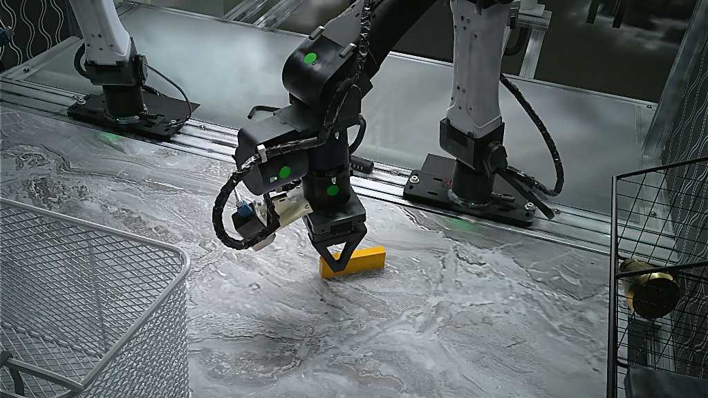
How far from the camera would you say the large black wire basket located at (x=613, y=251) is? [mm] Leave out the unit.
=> 438
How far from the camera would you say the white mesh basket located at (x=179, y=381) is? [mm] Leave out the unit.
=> 357
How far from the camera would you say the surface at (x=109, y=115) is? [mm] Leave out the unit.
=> 1155
